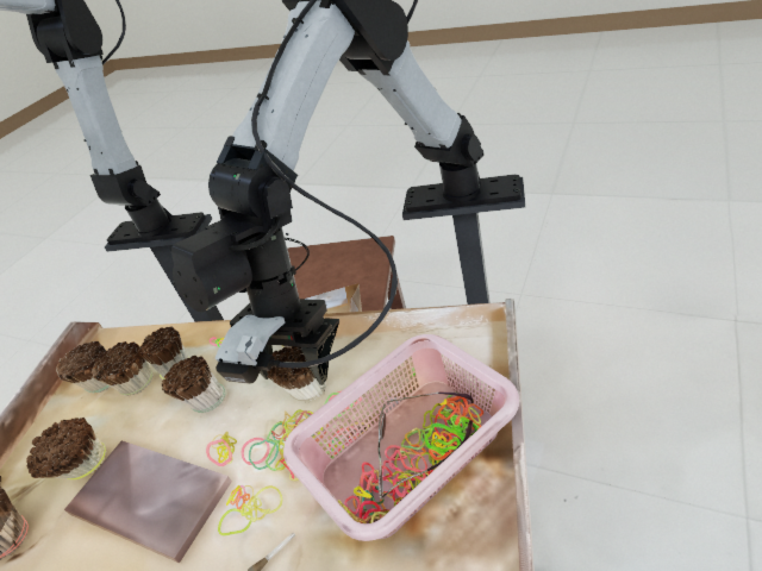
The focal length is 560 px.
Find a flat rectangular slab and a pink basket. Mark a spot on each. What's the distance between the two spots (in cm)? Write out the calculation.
Flat rectangular slab: pixel (135, 509), depth ~ 64.3 cm
Pink basket: pixel (338, 470), depth ~ 63.5 cm
Gap in the image plane ~ 24.0 cm
Depth gap = 64.3 - 63.5 = 0.8 cm
Total distance = sqrt(gap in the image plane**2 + depth gap**2) = sqrt(24.0**2 + 0.8**2) = 24.0 cm
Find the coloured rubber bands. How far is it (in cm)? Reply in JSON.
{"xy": [283, 424], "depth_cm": 69.5}
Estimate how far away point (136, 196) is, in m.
1.033
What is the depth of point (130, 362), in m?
0.776
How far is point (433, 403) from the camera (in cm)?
67.5
